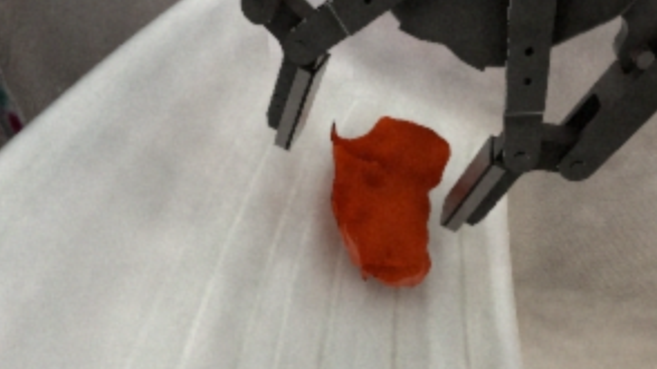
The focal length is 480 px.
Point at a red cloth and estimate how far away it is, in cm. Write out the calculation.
Location: (396, 168)
Opposite edges: (330, 202), (431, 202)
Apparent size = 431 - 330 = 101 px
Real size ~ 4.5 cm
Depth = focal length * real size / apparent size = 480 * 4.5 / 101 = 21.4 cm
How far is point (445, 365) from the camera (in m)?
0.181
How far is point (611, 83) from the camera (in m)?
0.158
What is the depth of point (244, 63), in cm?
24.6
